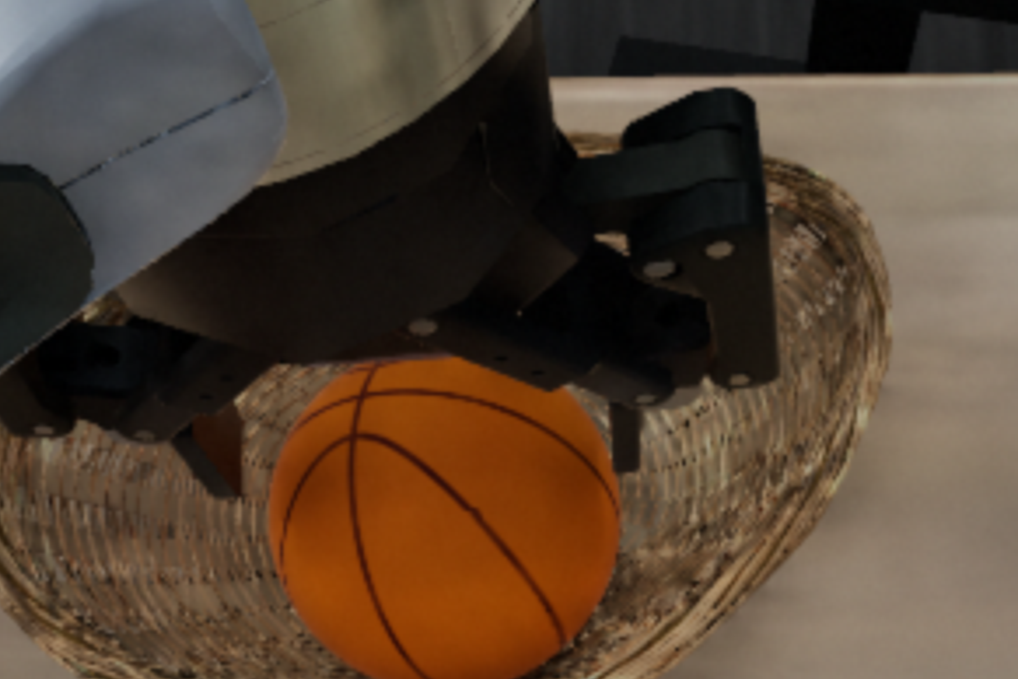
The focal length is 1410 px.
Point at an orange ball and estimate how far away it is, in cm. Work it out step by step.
Location: (519, 523)
Opposite edges: (270, 525), (621, 525)
Apparent size = 621 - 270 = 351 px
True size ≈ 8.5 cm
Depth = focal length × true size / apparent size = 1410 × 8.5 / 351 = 34.1 cm
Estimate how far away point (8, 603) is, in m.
0.338
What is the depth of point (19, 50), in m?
0.119
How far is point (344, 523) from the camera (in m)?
0.321
